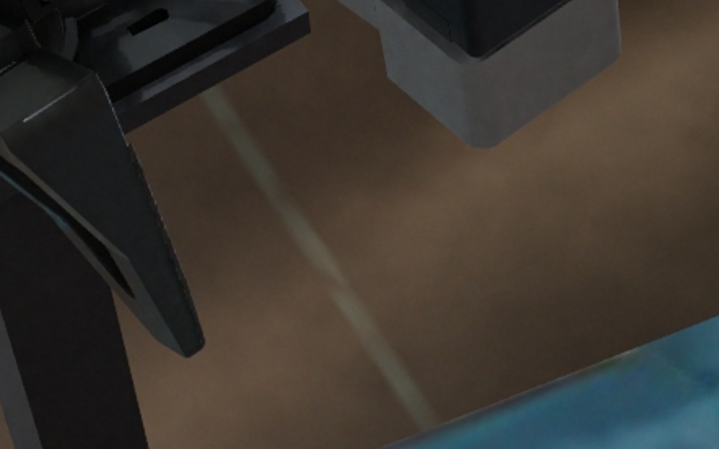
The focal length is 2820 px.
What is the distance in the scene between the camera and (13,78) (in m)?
0.50

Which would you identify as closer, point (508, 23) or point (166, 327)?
point (508, 23)

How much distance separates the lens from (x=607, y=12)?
1.499ft

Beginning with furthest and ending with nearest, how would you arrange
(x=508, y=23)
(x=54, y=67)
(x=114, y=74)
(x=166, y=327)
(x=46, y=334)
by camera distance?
(x=46, y=334) > (x=114, y=74) > (x=166, y=327) > (x=54, y=67) > (x=508, y=23)

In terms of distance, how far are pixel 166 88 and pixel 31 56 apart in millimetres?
420

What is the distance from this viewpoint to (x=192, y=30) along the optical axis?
927 mm

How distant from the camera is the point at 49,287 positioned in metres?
1.01

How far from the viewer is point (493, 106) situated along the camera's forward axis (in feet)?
1.48

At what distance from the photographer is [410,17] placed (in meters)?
0.45

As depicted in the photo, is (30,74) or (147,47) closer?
(30,74)

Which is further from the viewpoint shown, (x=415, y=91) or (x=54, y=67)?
(x=54, y=67)

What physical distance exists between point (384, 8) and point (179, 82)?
0.48 meters

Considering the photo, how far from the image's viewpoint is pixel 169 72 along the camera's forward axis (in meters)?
0.93

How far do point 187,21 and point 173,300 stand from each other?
1.324ft

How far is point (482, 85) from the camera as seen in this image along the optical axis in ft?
1.47

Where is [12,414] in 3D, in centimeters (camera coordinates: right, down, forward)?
(-13.7, 7.5, 111.0)

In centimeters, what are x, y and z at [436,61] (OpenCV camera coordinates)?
(1.2, -2.6, 44.9)

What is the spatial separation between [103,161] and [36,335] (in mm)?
531

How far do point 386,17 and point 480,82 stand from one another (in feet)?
0.07

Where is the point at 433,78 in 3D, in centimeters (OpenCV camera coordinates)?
(1.2, -2.3, 45.5)

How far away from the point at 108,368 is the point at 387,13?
0.63 metres

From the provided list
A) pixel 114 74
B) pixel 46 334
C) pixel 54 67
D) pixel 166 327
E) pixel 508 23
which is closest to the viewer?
pixel 508 23

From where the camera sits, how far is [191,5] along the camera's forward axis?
3.058 feet
